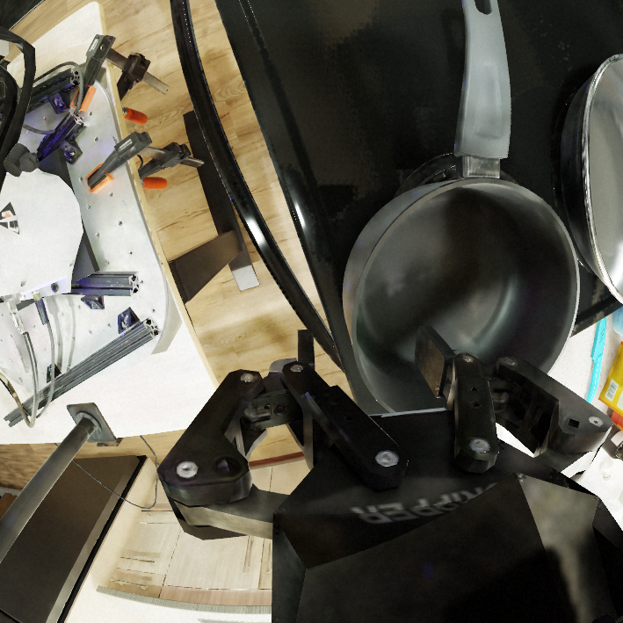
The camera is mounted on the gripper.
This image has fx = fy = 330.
gripper move to the spot at 241,1 (L/R, U/D, F/B):
Left: 8.7 centimetres, up: 26.2 centimetres, forward: 11.8 centimetres.
TCP centering move for the spot at 508,239:
Right: 15.7 centimetres, up: 4.5 centimetres.
tool tip to the spot at 508,239 along axis:
10.3 centimetres.
